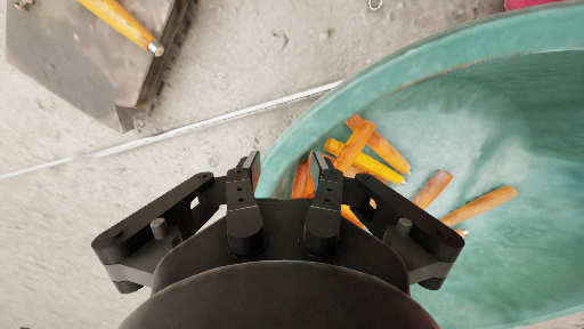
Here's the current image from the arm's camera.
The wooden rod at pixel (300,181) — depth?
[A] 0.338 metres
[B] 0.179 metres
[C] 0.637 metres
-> [A]
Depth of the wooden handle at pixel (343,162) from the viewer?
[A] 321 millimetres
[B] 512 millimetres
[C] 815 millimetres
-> [A]
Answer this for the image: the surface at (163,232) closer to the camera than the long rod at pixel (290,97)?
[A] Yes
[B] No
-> [A]
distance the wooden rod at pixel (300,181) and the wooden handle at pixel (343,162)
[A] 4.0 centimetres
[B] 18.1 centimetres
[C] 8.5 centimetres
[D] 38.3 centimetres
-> [C]
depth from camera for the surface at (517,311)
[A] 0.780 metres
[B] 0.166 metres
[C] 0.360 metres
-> [C]
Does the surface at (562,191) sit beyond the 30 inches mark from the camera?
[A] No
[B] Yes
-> [A]
